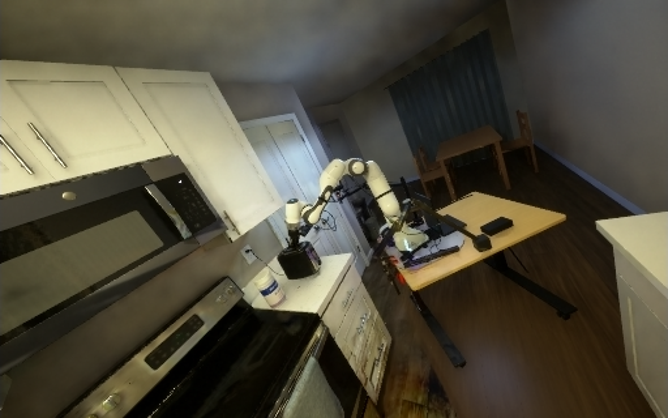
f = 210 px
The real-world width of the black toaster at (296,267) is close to twenty-four centimetres.
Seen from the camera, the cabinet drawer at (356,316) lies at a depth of one hundred thirty-five centimetres.
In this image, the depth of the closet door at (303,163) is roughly two hundred twenty-five centimetres.
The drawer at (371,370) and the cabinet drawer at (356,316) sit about thirty-five centimetres from each other.
